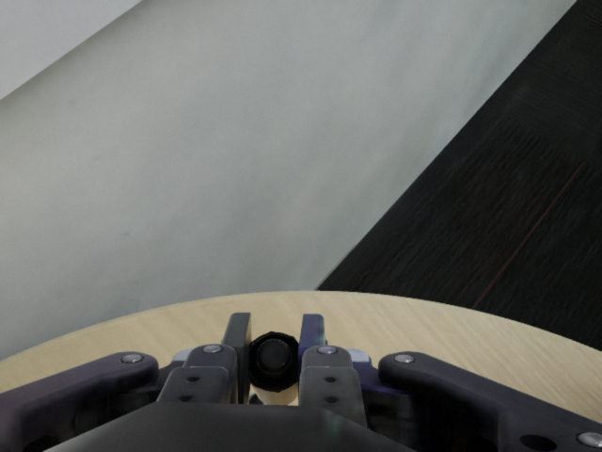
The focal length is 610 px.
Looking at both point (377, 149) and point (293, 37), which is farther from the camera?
point (377, 149)

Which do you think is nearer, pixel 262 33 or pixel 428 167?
pixel 262 33

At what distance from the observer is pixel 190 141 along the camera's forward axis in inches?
18.78

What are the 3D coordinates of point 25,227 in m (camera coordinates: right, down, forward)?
(-0.174, 0.001, 0.384)

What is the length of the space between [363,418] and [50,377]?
0.070 meters

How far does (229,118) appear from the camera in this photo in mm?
503

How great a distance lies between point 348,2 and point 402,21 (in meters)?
0.147

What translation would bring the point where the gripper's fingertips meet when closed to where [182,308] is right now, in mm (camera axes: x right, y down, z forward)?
(-63, 10, 166)

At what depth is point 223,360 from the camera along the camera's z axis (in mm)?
142

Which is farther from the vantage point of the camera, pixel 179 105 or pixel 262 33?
pixel 262 33

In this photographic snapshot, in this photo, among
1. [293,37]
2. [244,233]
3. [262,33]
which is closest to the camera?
[262,33]

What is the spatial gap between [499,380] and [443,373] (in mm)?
229

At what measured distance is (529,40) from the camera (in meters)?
1.336

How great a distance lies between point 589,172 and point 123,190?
1091mm

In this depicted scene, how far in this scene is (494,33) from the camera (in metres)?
1.043

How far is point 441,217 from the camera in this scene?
1198 mm

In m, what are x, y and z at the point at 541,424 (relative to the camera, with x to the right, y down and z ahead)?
(0.043, 0.036, 0.109)

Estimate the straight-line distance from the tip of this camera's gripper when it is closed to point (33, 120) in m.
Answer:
0.223

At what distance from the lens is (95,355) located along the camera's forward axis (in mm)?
347

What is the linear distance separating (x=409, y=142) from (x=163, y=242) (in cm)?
59.2

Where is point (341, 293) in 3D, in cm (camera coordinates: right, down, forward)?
(2.5, 4.1, 36.7)

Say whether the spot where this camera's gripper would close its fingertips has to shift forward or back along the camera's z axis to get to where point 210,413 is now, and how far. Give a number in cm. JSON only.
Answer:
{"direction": "back", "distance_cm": 13.6}

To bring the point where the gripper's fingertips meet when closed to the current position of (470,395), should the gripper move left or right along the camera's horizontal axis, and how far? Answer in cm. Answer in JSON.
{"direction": "right", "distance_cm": 4.2}

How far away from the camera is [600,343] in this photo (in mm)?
1069

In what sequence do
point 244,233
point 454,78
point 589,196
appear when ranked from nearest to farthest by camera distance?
point 244,233 < point 454,78 < point 589,196

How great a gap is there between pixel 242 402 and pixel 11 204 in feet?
0.865

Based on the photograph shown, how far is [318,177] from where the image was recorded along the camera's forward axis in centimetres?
76.0
